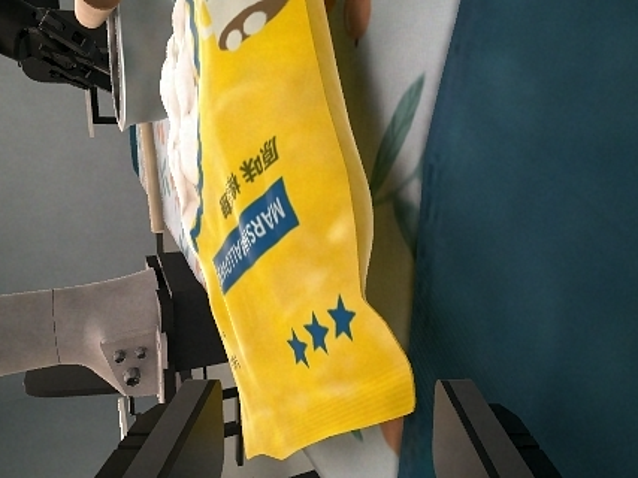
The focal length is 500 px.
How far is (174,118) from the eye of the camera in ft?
0.783

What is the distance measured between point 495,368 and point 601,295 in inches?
1.54

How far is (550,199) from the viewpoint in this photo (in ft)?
0.360

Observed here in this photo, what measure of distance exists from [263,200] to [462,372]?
0.271ft

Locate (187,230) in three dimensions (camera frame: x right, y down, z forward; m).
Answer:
(-0.062, -0.004, 0.236)

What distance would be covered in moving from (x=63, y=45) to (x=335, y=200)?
653 millimetres

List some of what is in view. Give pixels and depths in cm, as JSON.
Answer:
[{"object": "thin pale wooden stick", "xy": [153, 187], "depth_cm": 68.3}]

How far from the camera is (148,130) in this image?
694 millimetres

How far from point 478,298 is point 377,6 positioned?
0.101m

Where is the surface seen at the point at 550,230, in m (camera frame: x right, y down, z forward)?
(0.052, -0.002, 0.110)

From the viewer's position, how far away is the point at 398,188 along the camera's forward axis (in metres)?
0.163

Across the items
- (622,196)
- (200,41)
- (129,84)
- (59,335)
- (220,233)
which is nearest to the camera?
(622,196)

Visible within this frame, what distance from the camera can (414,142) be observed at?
15.3 centimetres

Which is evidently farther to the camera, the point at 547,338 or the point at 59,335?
the point at 59,335

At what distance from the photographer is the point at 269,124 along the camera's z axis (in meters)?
0.164

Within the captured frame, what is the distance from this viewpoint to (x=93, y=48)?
647mm

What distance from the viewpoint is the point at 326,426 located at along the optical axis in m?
0.159

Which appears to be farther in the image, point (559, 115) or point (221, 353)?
point (221, 353)
